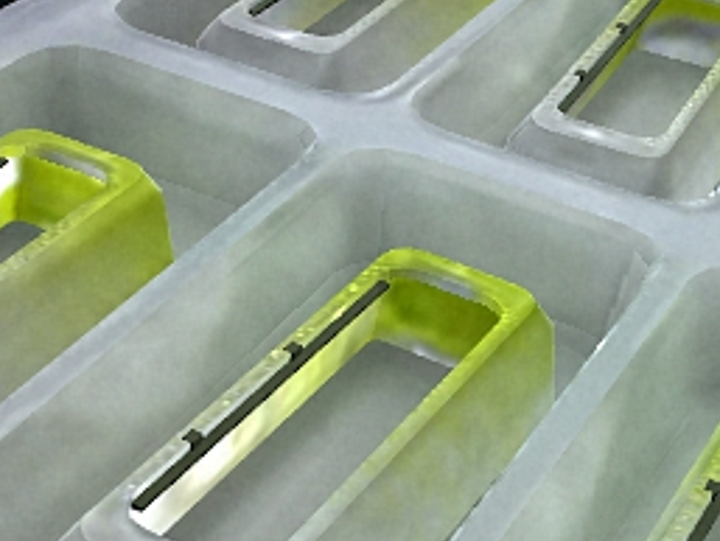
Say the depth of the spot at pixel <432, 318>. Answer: 24.0cm
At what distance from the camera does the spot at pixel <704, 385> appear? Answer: 24.3cm
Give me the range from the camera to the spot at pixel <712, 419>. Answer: 24.0cm
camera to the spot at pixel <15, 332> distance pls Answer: 22.0cm
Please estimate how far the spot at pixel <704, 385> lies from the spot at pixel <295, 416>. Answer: 5.4cm
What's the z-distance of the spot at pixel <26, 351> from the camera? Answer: 22.3cm
